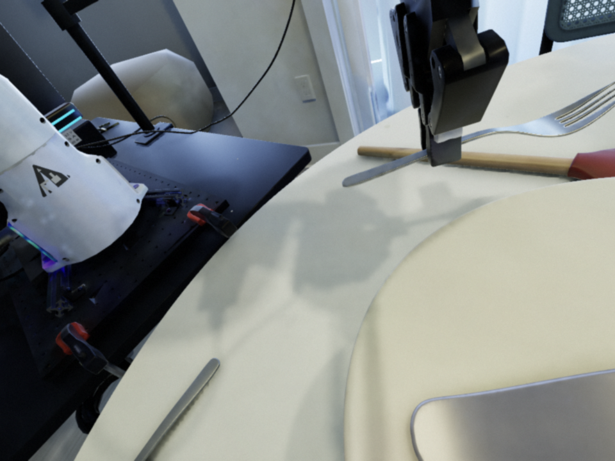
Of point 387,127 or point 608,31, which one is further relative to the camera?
point 608,31

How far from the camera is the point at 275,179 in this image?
0.47 meters

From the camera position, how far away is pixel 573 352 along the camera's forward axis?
0.332ft

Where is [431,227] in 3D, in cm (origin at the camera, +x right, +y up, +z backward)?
(11.9, 0.3, -30.8)

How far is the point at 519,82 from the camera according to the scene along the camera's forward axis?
1.368ft

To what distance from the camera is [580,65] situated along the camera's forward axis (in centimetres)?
40.0

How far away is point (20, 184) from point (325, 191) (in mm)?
363

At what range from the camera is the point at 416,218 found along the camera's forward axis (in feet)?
1.05

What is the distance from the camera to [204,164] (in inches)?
23.10

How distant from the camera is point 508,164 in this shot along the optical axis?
31.8cm

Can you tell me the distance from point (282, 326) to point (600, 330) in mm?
223

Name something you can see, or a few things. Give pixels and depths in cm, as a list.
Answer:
- silver fork (546, 128): 23.2 cm
- silver spoon (202, 377): 27.2 cm

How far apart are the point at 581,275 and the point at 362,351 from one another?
3.24 inches

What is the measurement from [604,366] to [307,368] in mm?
193

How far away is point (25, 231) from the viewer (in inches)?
15.32

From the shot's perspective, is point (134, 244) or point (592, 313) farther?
point (134, 244)

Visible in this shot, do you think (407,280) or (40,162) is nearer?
(407,280)

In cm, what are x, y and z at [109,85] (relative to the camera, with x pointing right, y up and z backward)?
(-45.0, 33.0, -68.7)
